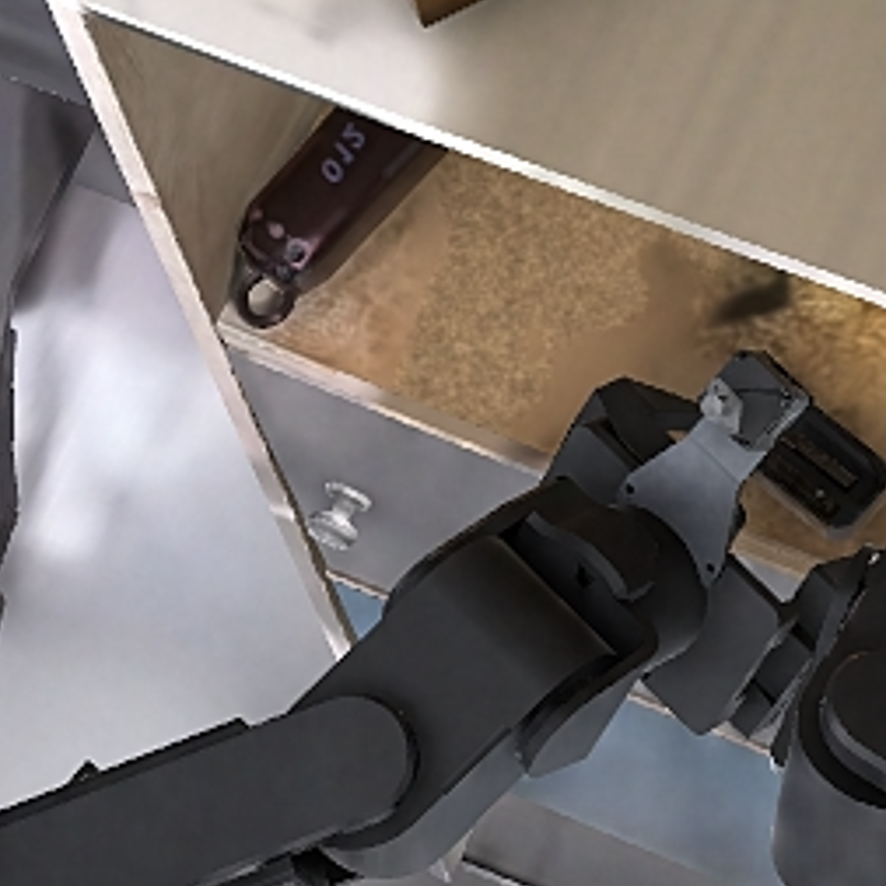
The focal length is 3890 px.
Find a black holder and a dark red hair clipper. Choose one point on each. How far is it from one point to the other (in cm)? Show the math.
Black holder: at (873, 499), depth ~ 142.8 cm
Dark red hair clipper: at (313, 215), depth ~ 144.9 cm
Difference in the image plane ~ 23.4 cm
Depth difference = 144.9 - 142.8 = 2.1 cm
Straight-line distance = sqrt(difference in the image plane**2 + depth difference**2) = sqrt(23.4**2 + 2.1**2) = 23.5 cm
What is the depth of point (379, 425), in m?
1.495
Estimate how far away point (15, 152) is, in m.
2.168
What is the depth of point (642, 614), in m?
1.292
